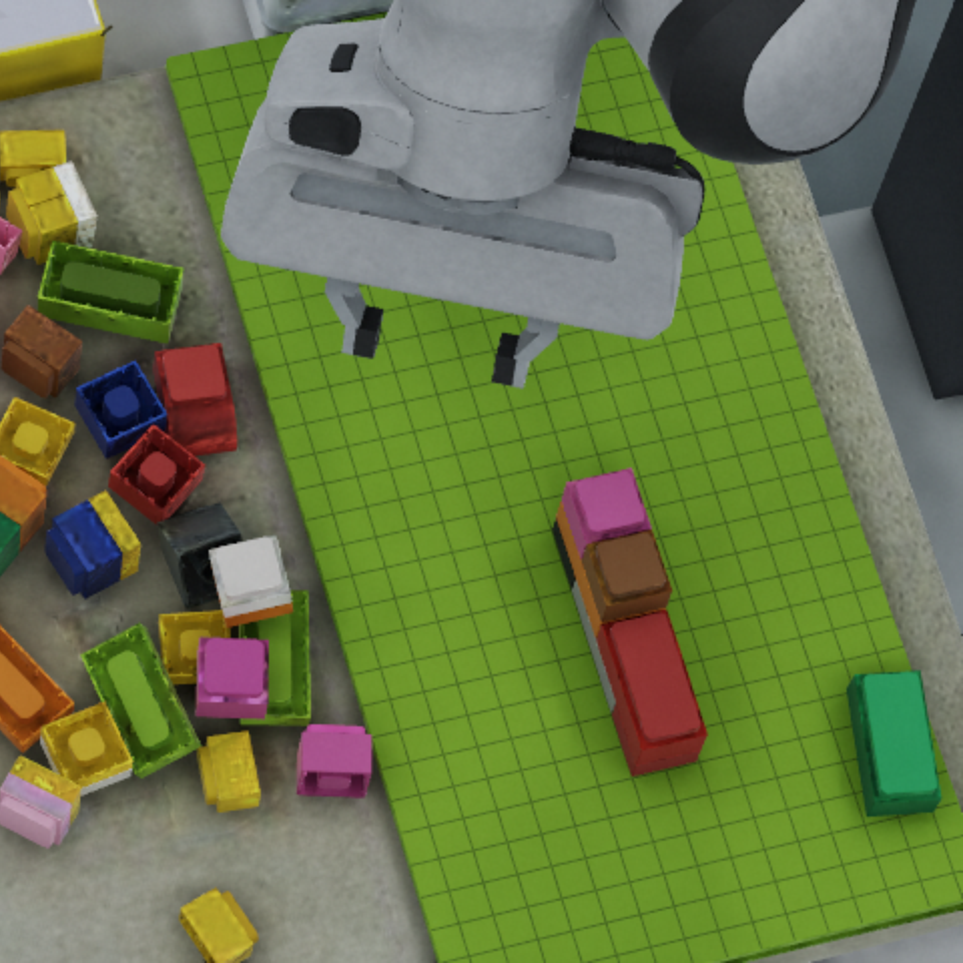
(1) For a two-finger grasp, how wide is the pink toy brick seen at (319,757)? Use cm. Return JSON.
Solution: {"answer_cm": 3}
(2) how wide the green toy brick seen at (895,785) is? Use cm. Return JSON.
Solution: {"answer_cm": 3}
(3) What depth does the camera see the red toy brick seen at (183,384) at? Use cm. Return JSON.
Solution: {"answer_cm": 231}
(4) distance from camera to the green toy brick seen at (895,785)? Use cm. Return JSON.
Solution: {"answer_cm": 224}
